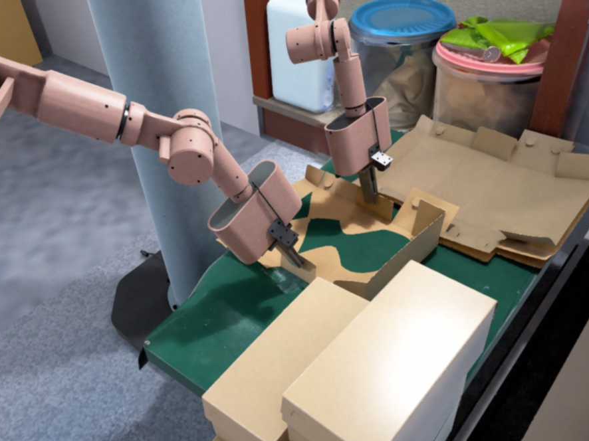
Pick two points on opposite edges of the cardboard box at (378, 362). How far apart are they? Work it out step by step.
Physical size: about 14.0 cm
Endpoints: (339, 334), (442, 408)
Size in the image = sqrt((442 - 339)^2 + (408 - 334)^2) = 127 px
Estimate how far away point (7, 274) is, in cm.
149.3
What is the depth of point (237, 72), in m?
1.800
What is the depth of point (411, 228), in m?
1.090
